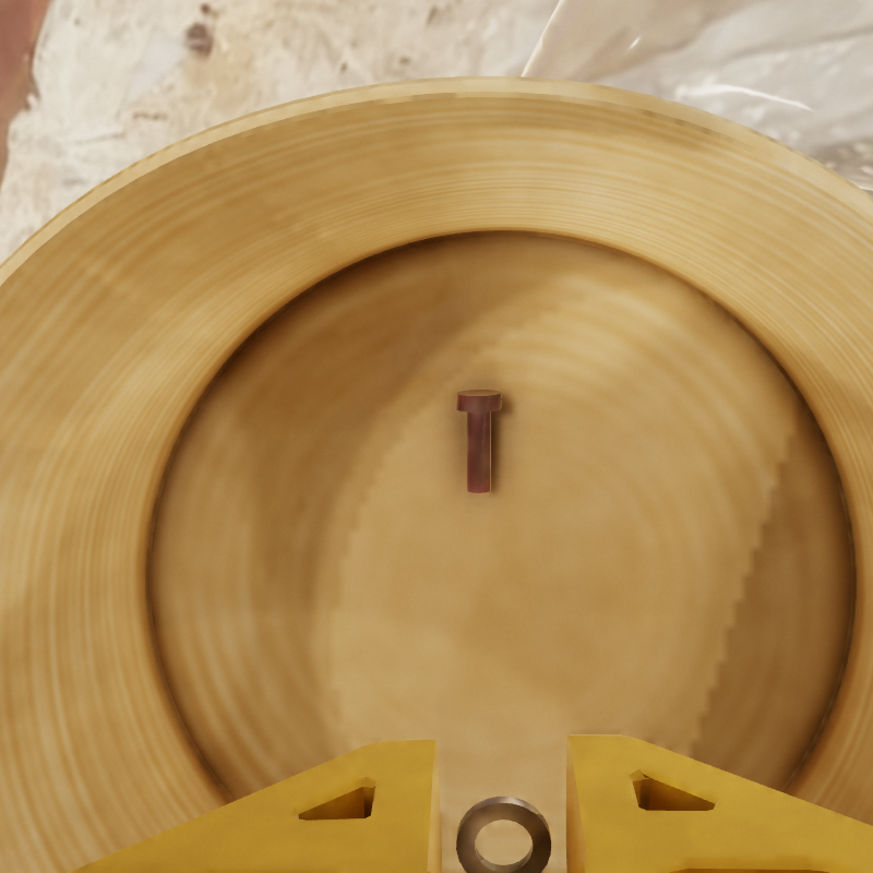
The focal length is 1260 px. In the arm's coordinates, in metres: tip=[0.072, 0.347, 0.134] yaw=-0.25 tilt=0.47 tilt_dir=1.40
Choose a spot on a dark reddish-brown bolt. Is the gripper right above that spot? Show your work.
Dark reddish-brown bolt: at (478, 446)
Spot straight below the gripper: (517, 521)
Error right in the picture ≈ -0.007 m
Error up in the picture ≈ 0.015 m
Picture right, in the arm's axes = (cos(yaw), sin(yaw)) = (cos(-0.25), sin(-0.25)) = (0.969, -0.247)
Picture up, in the arm's axes = (-sin(yaw), cos(yaw)) = (0.247, 0.969)
Move = error right × picture right + error up × picture up = -0.007 × (0.969, -0.247) + 0.015 × (0.247, 0.969) = (-0.003, 0.016) m
New position = tip + move = (0.072, 0.347) + (-0.003, 0.016) = (0.069, 0.363) m
Length of the move = √((-0.003)² + 0.016²) = 0.016 m
Lined up (within 0.02 m)? 0.016 < 0.02, so yes
